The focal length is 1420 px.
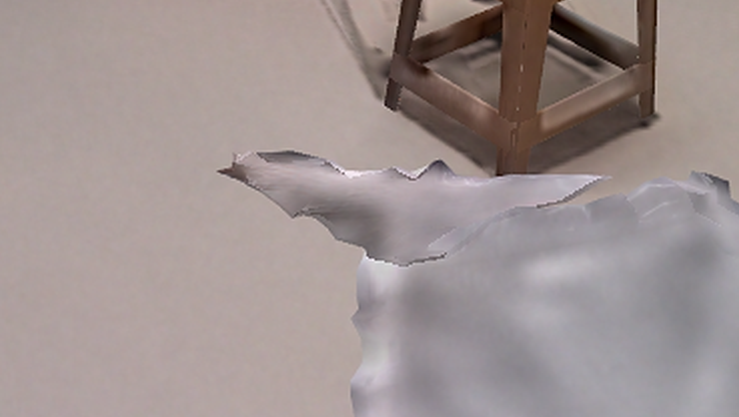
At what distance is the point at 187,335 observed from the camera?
1.87m

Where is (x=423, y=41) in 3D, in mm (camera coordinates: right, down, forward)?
(87, -271, 2307)

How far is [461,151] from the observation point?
2229 mm

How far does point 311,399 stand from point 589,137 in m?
0.74

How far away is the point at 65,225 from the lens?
2.05 metres

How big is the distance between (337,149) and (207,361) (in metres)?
0.52

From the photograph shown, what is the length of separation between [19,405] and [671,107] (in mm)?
1178

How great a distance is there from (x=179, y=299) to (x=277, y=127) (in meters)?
0.45

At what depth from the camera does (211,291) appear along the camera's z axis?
1.94m

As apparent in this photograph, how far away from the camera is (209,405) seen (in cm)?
176.3

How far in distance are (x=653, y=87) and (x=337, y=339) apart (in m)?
0.75

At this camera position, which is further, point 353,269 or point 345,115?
point 345,115

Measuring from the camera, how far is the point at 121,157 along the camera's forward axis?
7.200 ft

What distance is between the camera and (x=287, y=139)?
2.25 m

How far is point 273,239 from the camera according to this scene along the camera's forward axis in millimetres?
2037

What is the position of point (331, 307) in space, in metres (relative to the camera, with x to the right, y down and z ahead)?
(-0.052, 0.134, 1.920)

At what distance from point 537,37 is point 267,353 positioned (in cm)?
61.0

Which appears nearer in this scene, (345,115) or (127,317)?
(127,317)

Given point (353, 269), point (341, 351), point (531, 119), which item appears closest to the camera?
point (341, 351)

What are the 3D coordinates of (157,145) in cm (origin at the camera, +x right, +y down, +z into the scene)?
(-33.5, -10.0, 222.3)

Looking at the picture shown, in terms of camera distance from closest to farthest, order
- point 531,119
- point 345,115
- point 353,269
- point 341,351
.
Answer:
point 341,351 → point 353,269 → point 531,119 → point 345,115

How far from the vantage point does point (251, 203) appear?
2.11 metres

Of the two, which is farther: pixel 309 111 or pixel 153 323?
pixel 309 111
